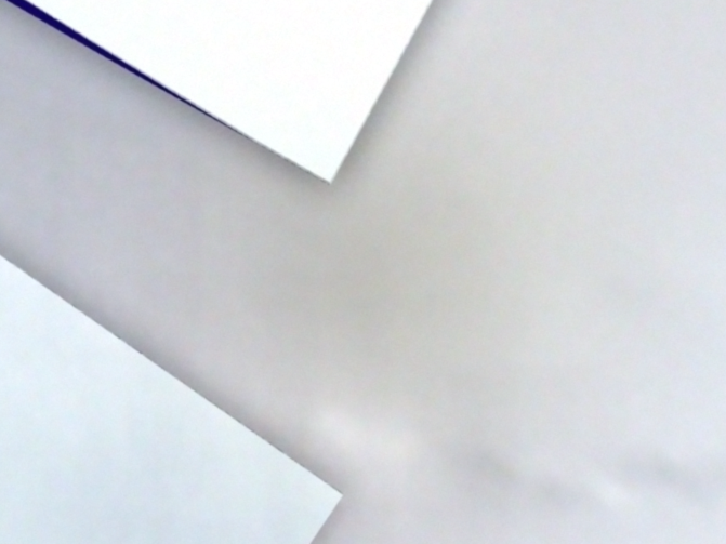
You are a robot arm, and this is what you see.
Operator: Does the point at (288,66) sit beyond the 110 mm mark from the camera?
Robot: yes
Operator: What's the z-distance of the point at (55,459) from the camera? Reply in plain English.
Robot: Estimated at 197 mm.
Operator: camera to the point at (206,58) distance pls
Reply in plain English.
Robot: 194 mm.
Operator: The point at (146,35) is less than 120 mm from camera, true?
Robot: no
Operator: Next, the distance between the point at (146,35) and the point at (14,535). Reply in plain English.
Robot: Best guess: 82 mm.
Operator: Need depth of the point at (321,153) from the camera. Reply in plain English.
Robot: Depth: 193 mm.
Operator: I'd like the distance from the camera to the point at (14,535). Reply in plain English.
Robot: Roughly 196 mm from the viewpoint.
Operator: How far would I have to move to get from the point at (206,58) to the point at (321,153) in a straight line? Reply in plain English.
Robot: ~24 mm
